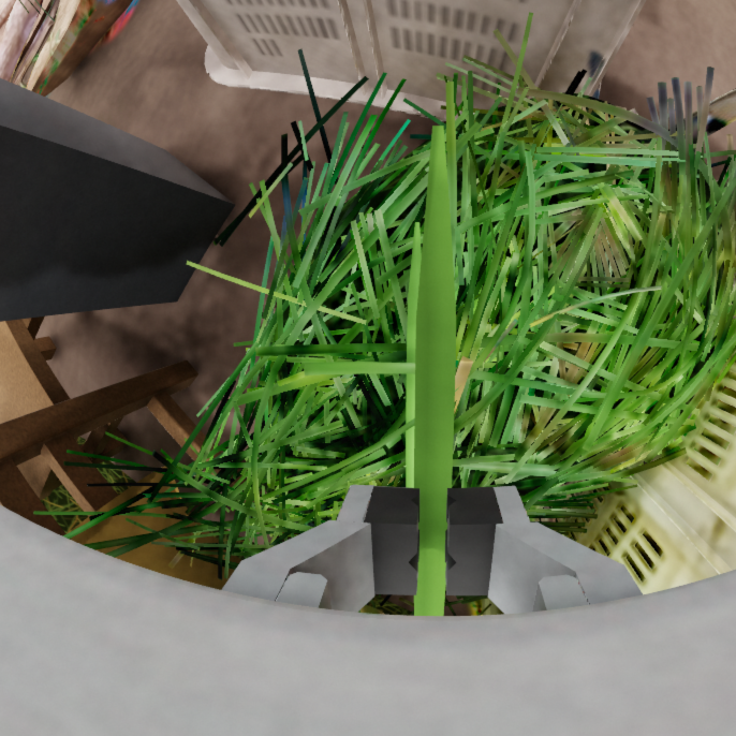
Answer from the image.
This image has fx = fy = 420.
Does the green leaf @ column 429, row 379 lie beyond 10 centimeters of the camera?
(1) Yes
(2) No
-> (2) No
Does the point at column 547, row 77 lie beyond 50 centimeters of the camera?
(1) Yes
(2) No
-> (2) No
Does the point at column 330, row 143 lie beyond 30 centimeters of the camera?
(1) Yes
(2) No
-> (1) Yes
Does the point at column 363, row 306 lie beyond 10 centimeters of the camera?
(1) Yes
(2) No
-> (1) Yes
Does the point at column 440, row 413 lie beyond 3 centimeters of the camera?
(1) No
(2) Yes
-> (2) Yes
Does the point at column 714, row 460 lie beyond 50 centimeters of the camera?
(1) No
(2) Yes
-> (1) No
